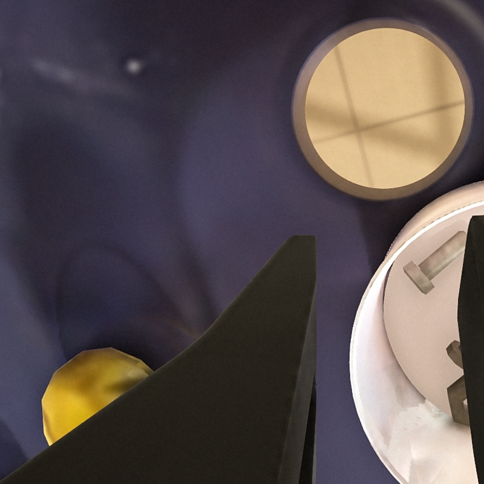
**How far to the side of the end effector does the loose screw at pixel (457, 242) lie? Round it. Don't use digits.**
Two centimetres to the right

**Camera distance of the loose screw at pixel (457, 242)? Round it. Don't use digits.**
Sixteen centimetres

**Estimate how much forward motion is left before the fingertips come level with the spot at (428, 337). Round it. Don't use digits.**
Six centimetres

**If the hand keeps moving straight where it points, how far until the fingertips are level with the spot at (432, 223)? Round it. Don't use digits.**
Four centimetres

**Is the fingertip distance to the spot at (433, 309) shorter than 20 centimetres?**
Yes

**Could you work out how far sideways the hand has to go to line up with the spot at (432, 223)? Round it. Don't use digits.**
One centimetre to the right

